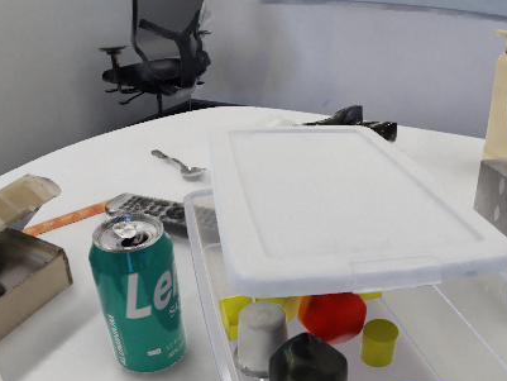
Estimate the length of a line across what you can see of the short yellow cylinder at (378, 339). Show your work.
True size ≈ 4.0 cm
Edges: (375, 366), (382, 318)
Size in the image = √((382 − 375)² + (366 − 318)²) = 49 px
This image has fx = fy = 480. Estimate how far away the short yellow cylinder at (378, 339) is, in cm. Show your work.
Distance from the camera = focal length × true size / size in the image = 480 × 4.0 / 49 = 39.2 cm
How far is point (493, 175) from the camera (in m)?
0.439
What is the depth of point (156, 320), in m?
0.337
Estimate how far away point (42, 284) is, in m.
0.420
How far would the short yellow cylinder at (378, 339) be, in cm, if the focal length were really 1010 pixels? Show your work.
Distance from the camera = focal length × true size / size in the image = 1010 × 4.0 / 49 = 82.4 cm
